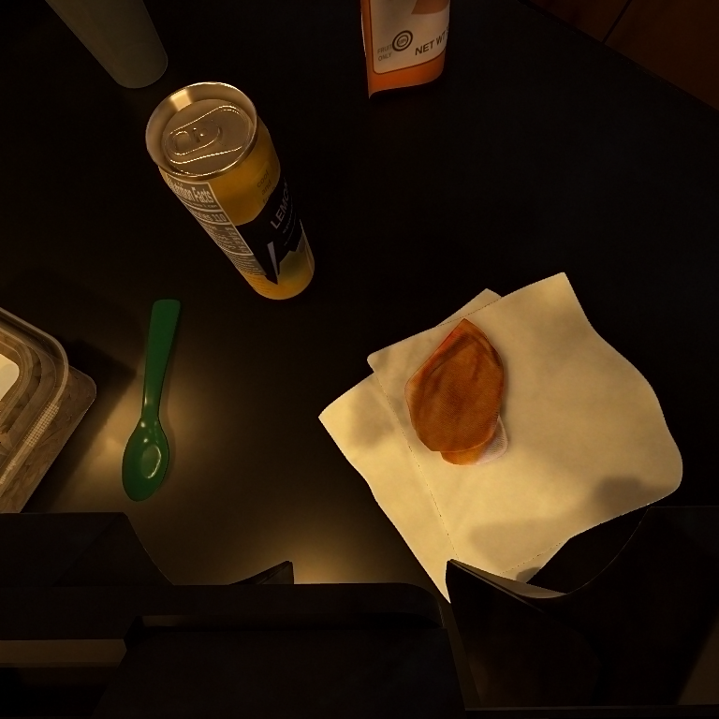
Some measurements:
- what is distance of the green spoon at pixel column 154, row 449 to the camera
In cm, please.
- approx. 27 centimetres
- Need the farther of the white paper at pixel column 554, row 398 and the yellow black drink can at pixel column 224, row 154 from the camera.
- the white paper
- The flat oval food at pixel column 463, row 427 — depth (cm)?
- approx. 25 centimetres
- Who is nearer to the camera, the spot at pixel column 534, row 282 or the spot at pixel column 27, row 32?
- the spot at pixel column 534, row 282
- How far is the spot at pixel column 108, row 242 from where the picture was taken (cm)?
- approx. 31 centimetres
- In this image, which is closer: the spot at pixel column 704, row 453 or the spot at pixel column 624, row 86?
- the spot at pixel column 704, row 453
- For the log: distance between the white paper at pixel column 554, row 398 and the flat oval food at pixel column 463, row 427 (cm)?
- approx. 7 centimetres
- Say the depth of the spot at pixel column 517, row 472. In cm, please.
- approx. 25 centimetres
